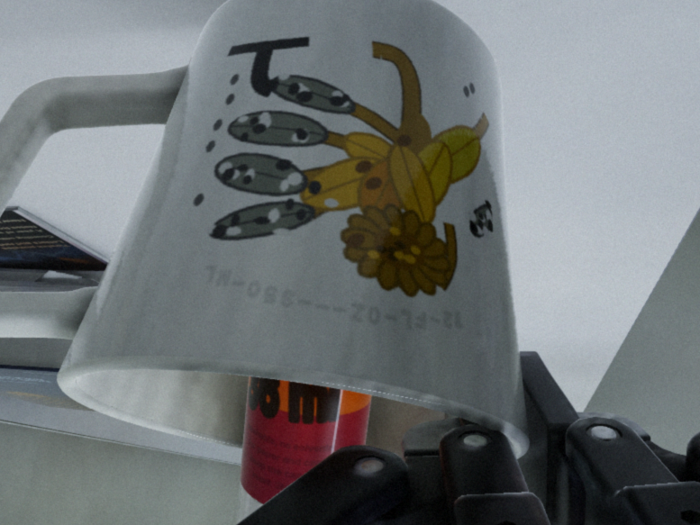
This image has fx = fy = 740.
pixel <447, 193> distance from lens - 0.135 metres
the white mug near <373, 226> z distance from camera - 0.124 metres
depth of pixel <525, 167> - 0.327 metres
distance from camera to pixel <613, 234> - 0.392 metres
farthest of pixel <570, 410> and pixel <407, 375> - pixel <570, 410>
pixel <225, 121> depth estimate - 0.138 metres
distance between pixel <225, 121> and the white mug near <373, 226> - 0.036 metres
